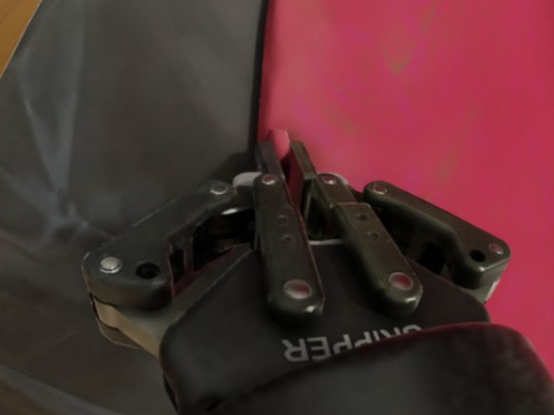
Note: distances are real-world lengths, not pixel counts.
How much distance lies between the point at (300, 74) and the point at (462, 118), point to point? 9.9 cm
Tell me how far into the scene the point at (356, 86) sits, measured from the camera. 17.4 cm
Depth difference? the point at (300, 74) vs. the point at (338, 201). 4.9 cm
depth from camera for the point at (102, 325) 9.0 cm
